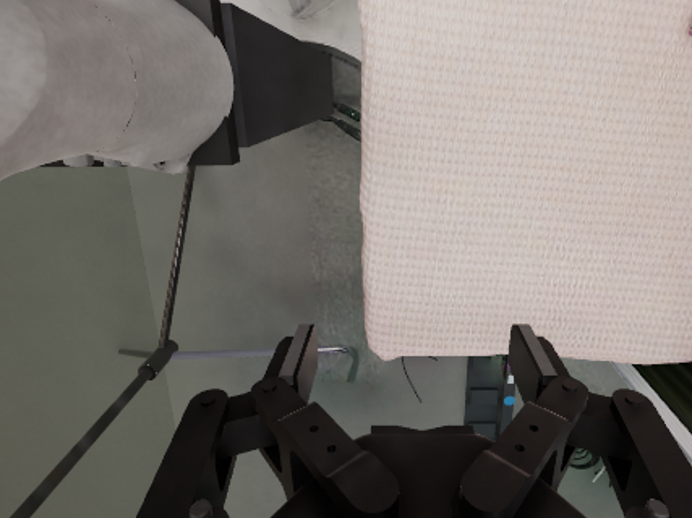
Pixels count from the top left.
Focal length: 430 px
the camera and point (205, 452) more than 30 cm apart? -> nope
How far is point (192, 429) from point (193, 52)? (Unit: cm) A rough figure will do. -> 34 cm
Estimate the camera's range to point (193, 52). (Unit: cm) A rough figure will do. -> 38 cm
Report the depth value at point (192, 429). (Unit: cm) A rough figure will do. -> 13 cm
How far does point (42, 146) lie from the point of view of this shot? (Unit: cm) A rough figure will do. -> 25 cm
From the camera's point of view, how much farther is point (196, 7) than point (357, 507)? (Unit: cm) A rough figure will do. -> 30 cm
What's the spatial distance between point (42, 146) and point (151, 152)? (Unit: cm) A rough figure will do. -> 14 cm
